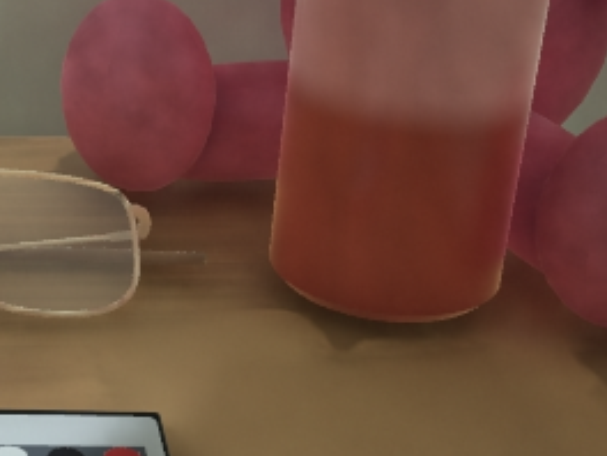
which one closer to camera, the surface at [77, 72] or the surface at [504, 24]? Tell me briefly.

The surface at [504, 24], it seems.

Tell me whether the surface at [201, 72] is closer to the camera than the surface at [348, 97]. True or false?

false

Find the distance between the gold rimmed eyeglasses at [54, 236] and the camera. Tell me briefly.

Roughly 0.388 metres.

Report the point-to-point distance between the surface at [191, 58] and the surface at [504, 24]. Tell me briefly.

I'd say 0.102 metres.

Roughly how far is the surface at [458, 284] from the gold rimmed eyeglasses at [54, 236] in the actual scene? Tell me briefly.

That's roughly 0.103 metres.

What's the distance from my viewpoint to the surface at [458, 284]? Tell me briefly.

That's 0.389 metres.

